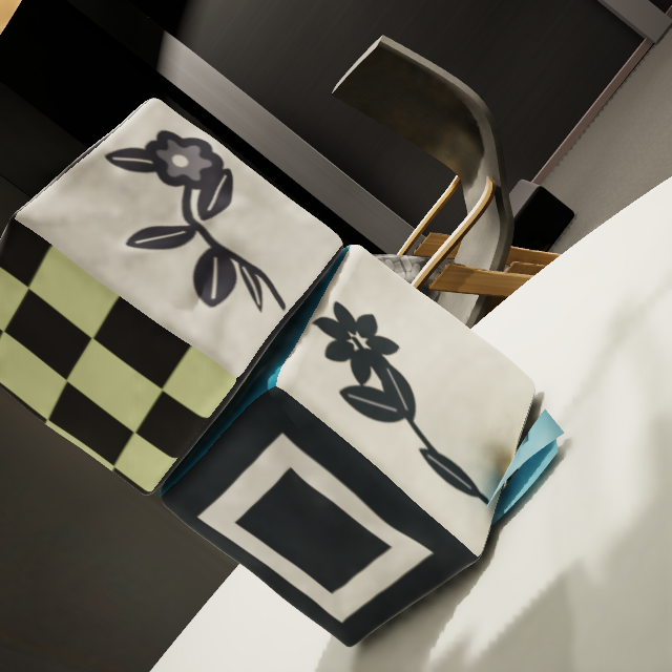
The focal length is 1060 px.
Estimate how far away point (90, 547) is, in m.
2.042
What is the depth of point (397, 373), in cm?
31.3
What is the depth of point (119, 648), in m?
1.819
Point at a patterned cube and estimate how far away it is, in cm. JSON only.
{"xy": [392, 473], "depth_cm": 29.1}
